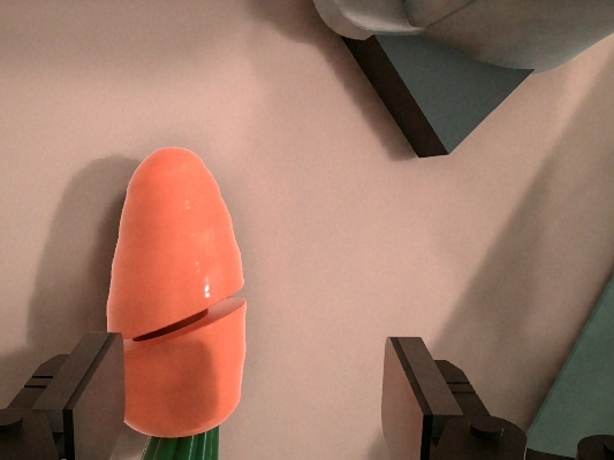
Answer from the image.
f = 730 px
**Question:** What's the 3D distance the orange carrot at (177,257) to the spot at pixel (148,104), in centimetres? Roughly is fine. Answer in JSON.
**Answer:** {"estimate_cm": 6}

**Question:** how far is the spot at pixel (552,309) from the spot at pixel (75,145) in real life
[centimetres] Roughly is fine. Answer in JSON.
**Answer:** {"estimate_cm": 19}

**Question:** Which is farther away in this picture, the spot at pixel (227,24) or the spot at pixel (1,321)? Answer in JSON.
**Answer:** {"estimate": "spot at pixel (227,24)"}

**Question:** Between the spot at pixel (148,104) and the spot at pixel (204,365), which is at greater depth? Answer in JSON.
**Answer:** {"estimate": "spot at pixel (148,104)"}

**Question:** Let me know whether the orange carrot at (177,257) is farther from the camera than 24 cm. Answer in JSON.
**Answer:** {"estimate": false}

**Question:** Give me the depth of the spot at pixel (552,309). [centimetres] Roughly is fine. Answer in JSON.
**Answer:** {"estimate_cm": 29}

